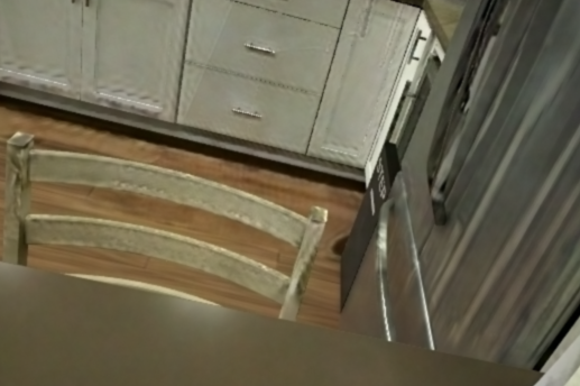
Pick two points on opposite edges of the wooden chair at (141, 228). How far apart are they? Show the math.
Real size ≈ 41.5 cm
Edges: (4, 194), (310, 271)
Size in pixels = √((310 − 4)² + (271 − 194)²) = 316 px
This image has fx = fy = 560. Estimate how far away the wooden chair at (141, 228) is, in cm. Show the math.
Depth = focal length × real size / size in pixels = 560 × 41.5 / 316 = 73.5 cm
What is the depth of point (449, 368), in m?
0.62
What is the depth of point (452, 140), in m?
0.98
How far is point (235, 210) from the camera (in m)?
0.78
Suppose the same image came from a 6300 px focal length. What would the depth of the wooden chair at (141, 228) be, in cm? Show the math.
Depth = focal length × real size / size in pixels = 6300 × 41.5 / 316 = 827.4 cm
